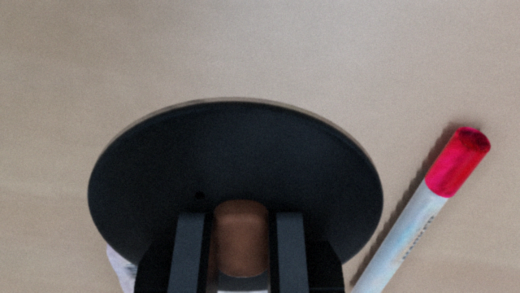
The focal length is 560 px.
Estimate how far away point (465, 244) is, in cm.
32.1
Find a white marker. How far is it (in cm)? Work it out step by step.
Position in the image: (418, 219)
Edges: (387, 235), (411, 250)
Size in the image = sqrt((411 - 387)^2 + (250 - 235)^2) = 28 px
Real size ≈ 1.4 cm
Depth = focal length * real size / size in the image = 560 * 1.4 / 28 = 28.0 cm
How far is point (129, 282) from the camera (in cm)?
32.0
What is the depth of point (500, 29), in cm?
22.1
